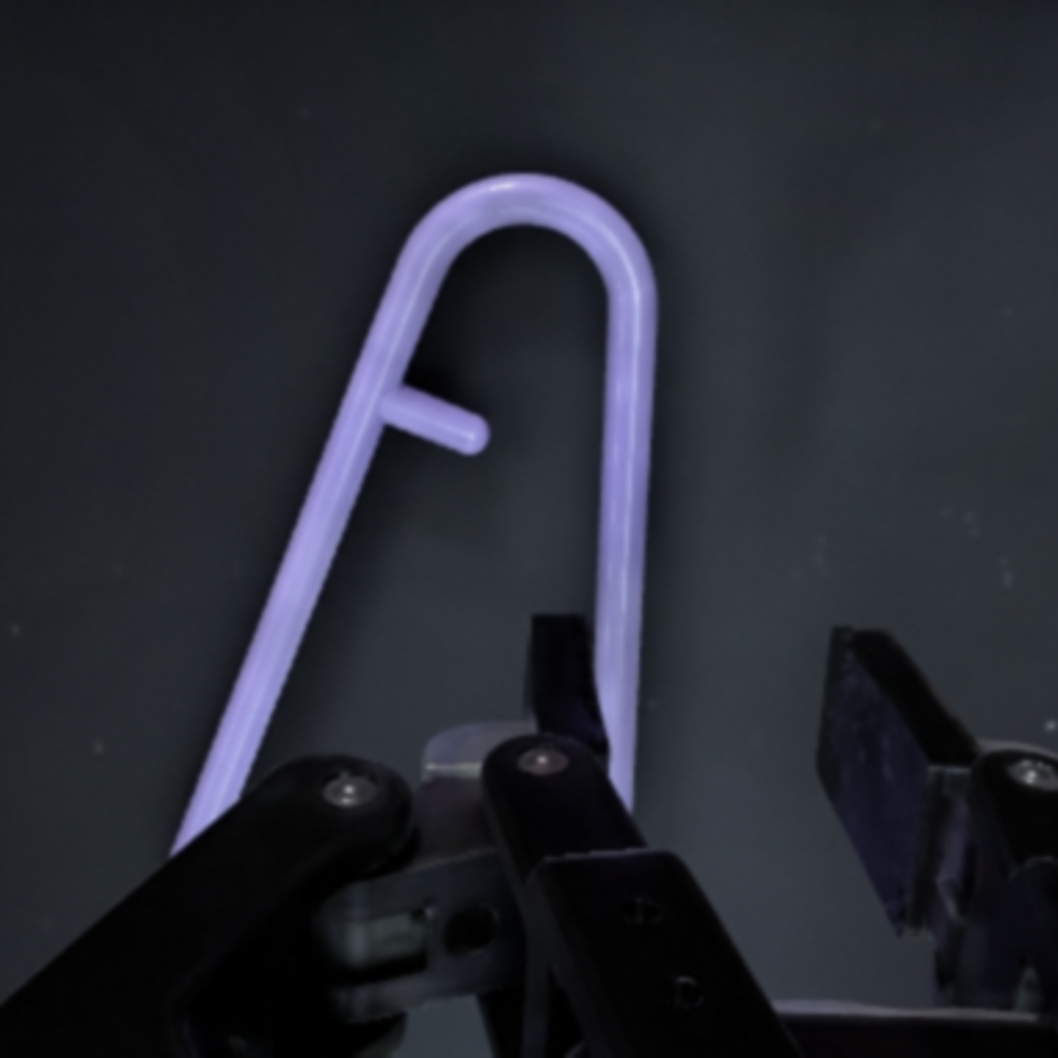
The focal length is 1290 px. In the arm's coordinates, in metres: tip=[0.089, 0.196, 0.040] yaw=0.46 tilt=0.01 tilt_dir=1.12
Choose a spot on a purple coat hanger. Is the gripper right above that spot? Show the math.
Purple coat hanger: pixel (398, 343)
Spot straight below the gripper: (661, 601)
Gap right in the image ≈ -0.041 m
Gap up in the image ≈ 0.041 m
Image right, in the arm's axes = (cos(yaw), sin(yaw)) = (cos(0.46), sin(0.46)) = (0.896, 0.444)
Image up, in the arm's axes = (-sin(yaw), cos(yaw)) = (-0.444, 0.896)
Move = gap right * image right + gap up * image up = -0.041 * (0.896, 0.444) + 0.041 * (-0.444, 0.896) = (-0.055, 0.019) m
New position = tip + move = (0.089, 0.196) + (-0.055, 0.019) = (0.034, 0.215) m
Length of the move = sqrt((-0.055)^2 + 0.019^2) = 0.058 m
Lined up (within 0.02 m)? 0.058 >= 0.02, so no
